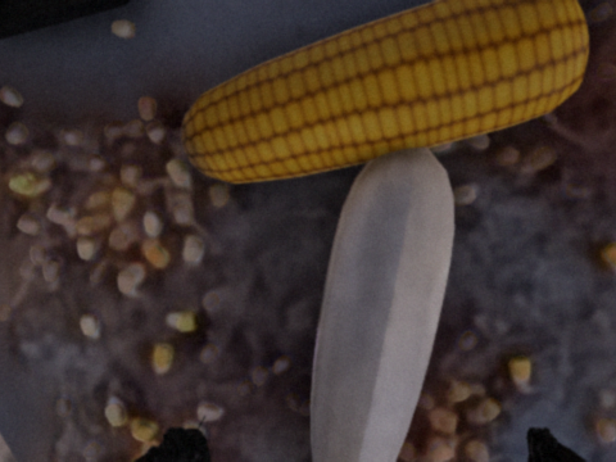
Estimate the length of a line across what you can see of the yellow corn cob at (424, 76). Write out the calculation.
Actual span ~ 13.5 cm
Edge pixels: (181, 139), (587, 34)
Span in the image = sqrt((587 - 181)**2 + (139 - 34)**2) = 419 px
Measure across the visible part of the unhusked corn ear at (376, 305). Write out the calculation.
Actual span ~ 4.2 cm
Edge pixels: (323, 295), (438, 318)
Span in the image = sqrt((438 - 323)**2 + (318 - 295)**2) = 117 px
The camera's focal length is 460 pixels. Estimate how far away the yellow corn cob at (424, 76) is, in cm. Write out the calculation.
Distance from the camera = focal length * actual span / span in the image = 460 * 13.5 / 419 = 14.8 cm
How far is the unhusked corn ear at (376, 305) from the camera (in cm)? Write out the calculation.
Distance from the camera = focal length * actual span / span in the image = 460 * 4.2 / 117 = 16.5 cm
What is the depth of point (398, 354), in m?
0.153
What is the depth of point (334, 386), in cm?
15.8
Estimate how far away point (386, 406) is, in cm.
15.6
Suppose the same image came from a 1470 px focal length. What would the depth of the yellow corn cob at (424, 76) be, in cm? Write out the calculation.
Distance from the camera = focal length * actual span / span in the image = 1470 * 13.5 / 419 = 47.4 cm
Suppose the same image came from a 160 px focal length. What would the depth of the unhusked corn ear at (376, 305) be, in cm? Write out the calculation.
Distance from the camera = focal length * actual span / span in the image = 160 * 4.2 / 117 = 5.7 cm
